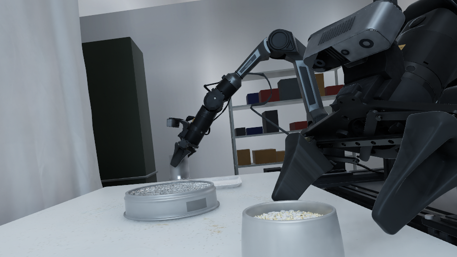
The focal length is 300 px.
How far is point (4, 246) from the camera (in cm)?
50.4
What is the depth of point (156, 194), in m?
0.568
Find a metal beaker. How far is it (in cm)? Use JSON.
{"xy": [179, 171], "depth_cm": 95.5}
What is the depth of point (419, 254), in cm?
30.8
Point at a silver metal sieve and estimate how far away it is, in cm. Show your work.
Location: (169, 207)
Opposite edges: (125, 206), (216, 195)
Size in the image = sqrt((216 - 125)^2 + (206 - 195)^2) = 92 px
Actual size: about 18.6 cm
Distance from the camera = focal length * actual size / size in the image = 300 * 18.6 / 92 = 60.7 cm
